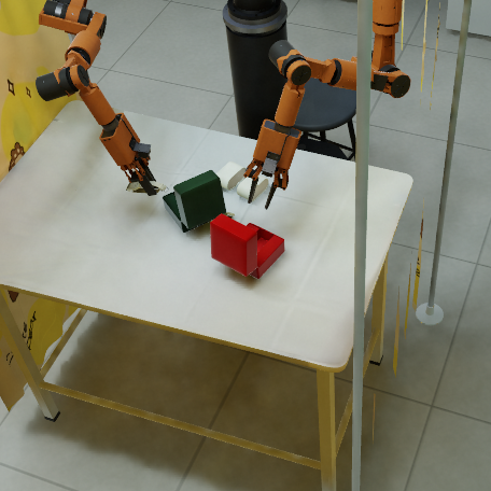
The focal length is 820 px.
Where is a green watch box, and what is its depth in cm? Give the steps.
Location: (208, 199)
Endpoints: (186, 179), (206, 222)
Size in the image = √((206 - 186)² + (222 - 179)²) = 47 px
Actual size ≈ 11.5 cm
Distance = focal length · actual size / size in the image = 820 · 11.5 / 47 = 200.6 cm
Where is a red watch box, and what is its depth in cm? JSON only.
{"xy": [228, 248], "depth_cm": 177.6}
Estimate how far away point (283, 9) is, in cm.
208.8
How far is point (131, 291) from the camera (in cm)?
184.2
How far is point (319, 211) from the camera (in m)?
1.994
